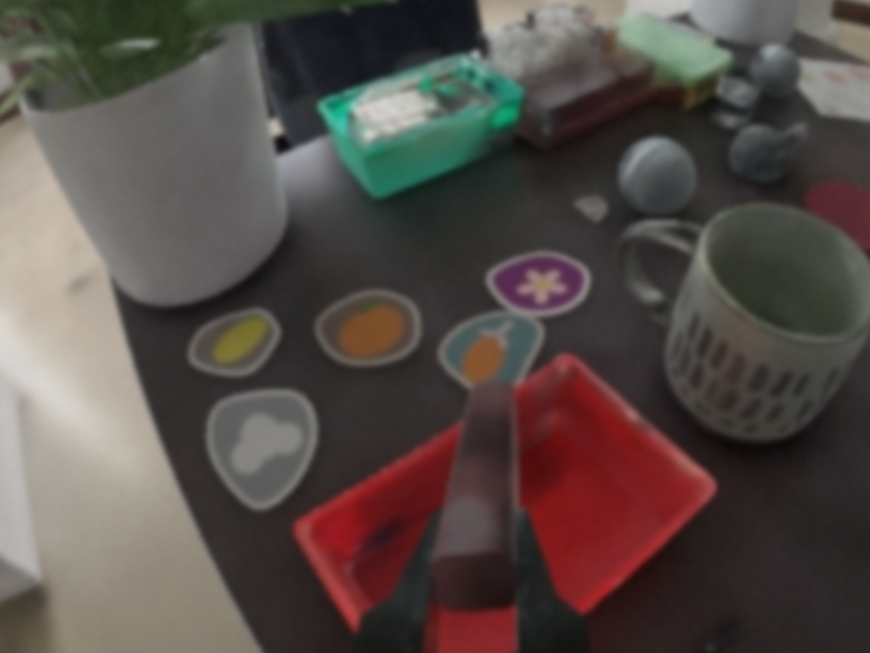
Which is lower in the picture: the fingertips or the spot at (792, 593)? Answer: The spot at (792, 593).
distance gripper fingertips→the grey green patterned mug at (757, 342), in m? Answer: 0.156 m.
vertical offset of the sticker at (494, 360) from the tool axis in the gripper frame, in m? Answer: Down: 0.085 m.
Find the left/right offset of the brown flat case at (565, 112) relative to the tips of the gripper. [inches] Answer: Right: 2.0 in.
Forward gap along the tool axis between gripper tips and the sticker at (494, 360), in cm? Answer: 18.0 cm.
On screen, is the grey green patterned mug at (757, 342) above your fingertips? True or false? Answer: True.
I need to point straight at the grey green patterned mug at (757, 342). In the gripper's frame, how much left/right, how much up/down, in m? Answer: Right: 0.112 m and down: 0.026 m.
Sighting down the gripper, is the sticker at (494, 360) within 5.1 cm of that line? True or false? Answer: False.
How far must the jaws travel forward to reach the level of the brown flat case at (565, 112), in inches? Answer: 15.3 in.
